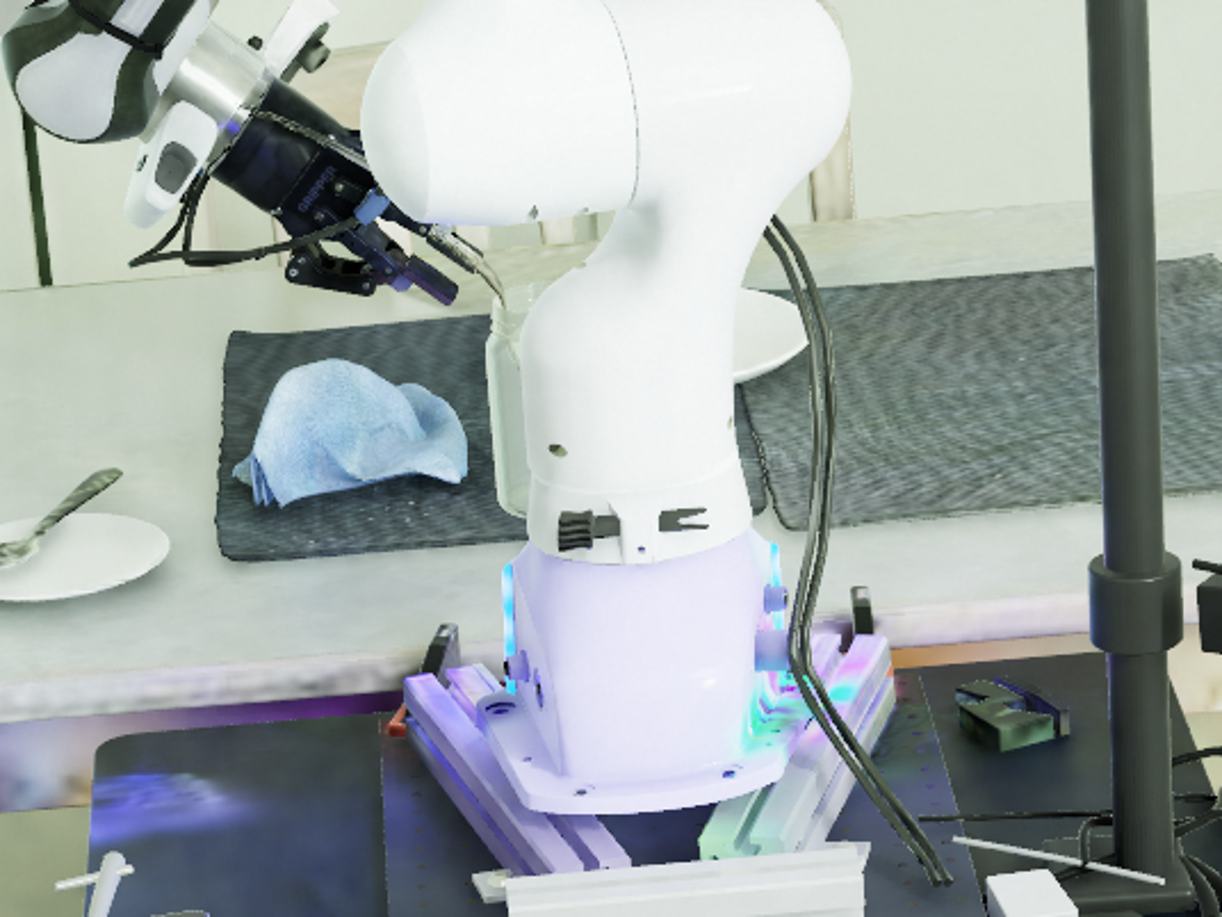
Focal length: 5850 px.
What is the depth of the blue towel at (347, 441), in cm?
373.5
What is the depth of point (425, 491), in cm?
360.3
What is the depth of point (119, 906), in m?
3.11
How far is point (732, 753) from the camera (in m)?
3.03
